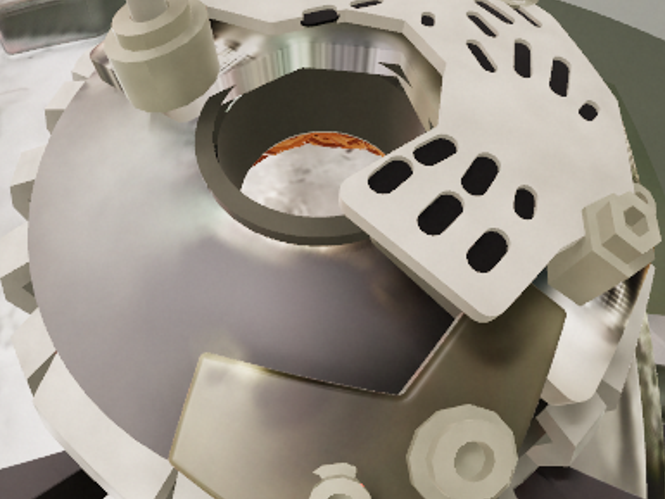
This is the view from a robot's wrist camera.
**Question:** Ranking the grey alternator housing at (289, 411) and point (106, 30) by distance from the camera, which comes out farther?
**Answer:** point (106, 30)

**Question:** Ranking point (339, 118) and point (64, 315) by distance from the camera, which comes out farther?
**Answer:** point (339, 118)

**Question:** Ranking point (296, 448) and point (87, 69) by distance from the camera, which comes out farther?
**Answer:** point (87, 69)

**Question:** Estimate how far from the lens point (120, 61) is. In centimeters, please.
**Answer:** 5.1

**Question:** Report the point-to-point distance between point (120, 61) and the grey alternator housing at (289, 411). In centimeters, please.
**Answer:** 5.1

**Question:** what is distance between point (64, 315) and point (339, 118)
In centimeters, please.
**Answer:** 6.5

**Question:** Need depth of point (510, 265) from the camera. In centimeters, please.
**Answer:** 4.0

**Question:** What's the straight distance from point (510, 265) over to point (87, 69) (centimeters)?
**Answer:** 8.9

